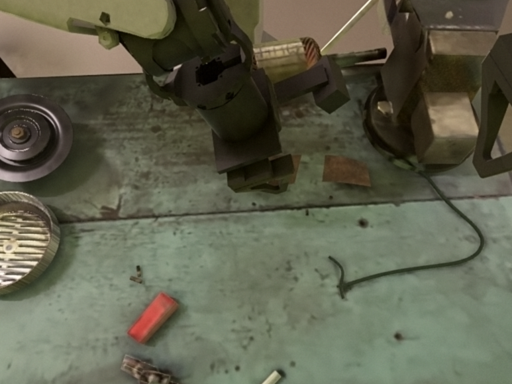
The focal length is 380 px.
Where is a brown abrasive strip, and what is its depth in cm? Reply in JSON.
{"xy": [336, 167], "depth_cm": 48.5}
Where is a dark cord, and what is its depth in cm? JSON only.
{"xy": [460, 213], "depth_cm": 46.1}
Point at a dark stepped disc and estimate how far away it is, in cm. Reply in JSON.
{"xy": [20, 147], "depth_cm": 43.2}
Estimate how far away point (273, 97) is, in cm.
39.6
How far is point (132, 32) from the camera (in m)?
0.23
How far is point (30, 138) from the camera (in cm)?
43.6
